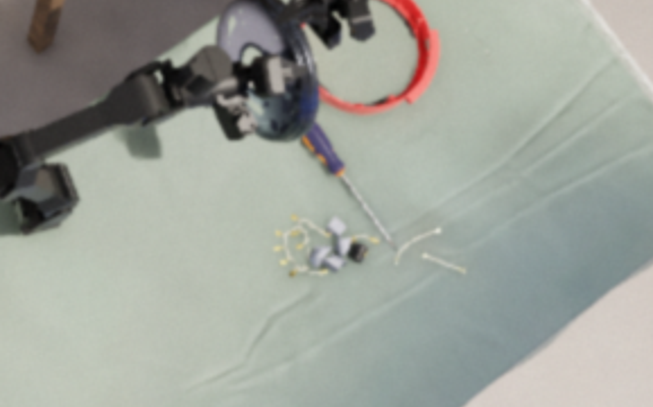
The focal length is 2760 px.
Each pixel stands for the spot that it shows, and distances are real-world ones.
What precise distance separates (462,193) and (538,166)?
141 mm

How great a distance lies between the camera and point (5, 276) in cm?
438.0

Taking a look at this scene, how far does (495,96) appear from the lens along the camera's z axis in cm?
460.8

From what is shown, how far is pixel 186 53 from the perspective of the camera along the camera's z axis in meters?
4.53

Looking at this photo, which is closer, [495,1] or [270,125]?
[270,125]

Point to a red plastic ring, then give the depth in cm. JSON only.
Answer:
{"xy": [412, 93], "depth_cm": 453.6}

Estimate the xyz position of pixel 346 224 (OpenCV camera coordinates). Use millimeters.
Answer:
(33, 35, 4504)

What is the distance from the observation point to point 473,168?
456.8 cm

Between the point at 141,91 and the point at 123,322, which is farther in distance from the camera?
the point at 123,322

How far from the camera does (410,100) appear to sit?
4.53m

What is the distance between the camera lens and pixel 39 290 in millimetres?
4384

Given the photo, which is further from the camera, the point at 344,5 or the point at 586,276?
the point at 586,276

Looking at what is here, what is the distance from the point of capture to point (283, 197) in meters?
4.50

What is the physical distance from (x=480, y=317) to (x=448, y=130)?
0.32 meters

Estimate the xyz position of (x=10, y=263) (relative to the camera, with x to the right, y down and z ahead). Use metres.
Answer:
(-0.503, 0.095, 4.387)

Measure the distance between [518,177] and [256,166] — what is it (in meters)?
0.44

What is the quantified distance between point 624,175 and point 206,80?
3.198ft

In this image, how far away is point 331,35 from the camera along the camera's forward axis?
13.637ft
